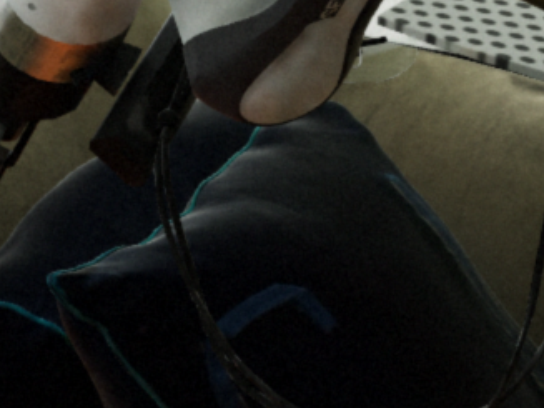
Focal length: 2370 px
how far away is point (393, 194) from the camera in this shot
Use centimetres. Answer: 184
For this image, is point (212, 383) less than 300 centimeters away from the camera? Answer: Yep.
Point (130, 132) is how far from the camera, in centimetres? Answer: 146
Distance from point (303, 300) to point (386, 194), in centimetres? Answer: 19
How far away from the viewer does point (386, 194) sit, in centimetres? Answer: 184
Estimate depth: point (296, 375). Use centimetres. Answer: 165
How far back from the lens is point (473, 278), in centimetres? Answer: 186
